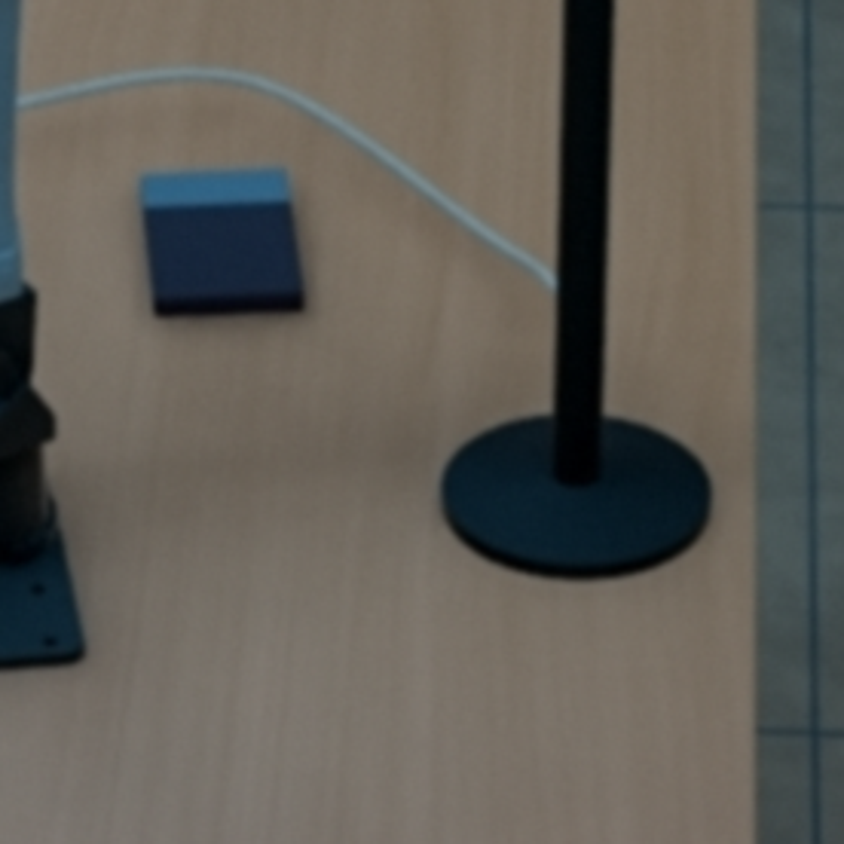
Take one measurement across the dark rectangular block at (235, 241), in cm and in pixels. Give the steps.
Actual size ≈ 7.1 cm
Edge pixels: (147, 248), (296, 237)
Size in the image = √((296 − 147)² + (248 − 237)²) = 149 px
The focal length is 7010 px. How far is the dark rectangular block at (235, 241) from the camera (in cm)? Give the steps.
Distance from the camera = focal length × actual size / size in the image = 7010 × 7.1 / 149 = 334.0 cm
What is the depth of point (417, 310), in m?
3.26
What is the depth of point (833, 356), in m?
4.57
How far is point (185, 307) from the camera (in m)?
3.25
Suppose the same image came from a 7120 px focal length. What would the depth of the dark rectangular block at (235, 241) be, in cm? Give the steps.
Distance from the camera = focal length × actual size / size in the image = 7120 × 7.1 / 149 = 339.3 cm
